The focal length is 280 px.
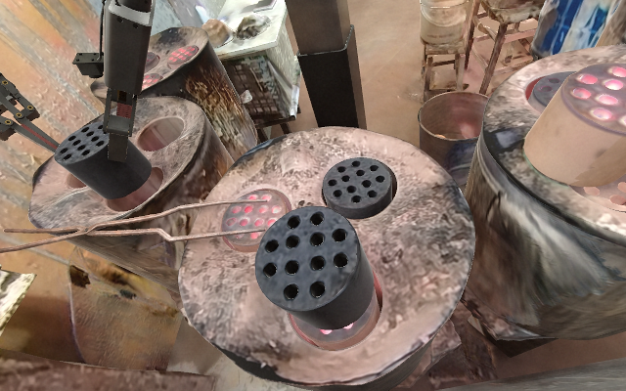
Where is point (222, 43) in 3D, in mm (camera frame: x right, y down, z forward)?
(-368, -618, 1124)

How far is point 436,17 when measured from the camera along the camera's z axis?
137.6 cm

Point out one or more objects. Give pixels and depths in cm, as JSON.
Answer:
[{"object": "black briquette", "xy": [78, 149], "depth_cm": 43.6}]

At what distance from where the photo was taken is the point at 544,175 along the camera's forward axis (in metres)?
0.327

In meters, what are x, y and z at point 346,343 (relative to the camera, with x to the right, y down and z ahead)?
(0.036, 0.156, 0.292)

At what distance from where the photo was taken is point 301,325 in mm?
303

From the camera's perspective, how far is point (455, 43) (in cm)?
145.2

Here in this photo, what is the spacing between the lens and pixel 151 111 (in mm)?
667

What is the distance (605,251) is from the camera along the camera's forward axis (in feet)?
0.999

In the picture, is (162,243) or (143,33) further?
(162,243)

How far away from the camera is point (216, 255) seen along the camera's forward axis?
1.242 ft

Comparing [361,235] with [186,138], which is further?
[186,138]

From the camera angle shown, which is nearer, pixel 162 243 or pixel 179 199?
pixel 179 199

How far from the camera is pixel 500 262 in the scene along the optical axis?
46.5cm

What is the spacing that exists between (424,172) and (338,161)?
0.131 m

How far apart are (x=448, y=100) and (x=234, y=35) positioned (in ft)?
3.188

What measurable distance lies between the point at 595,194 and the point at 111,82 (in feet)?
1.937

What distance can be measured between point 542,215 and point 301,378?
0.330 meters
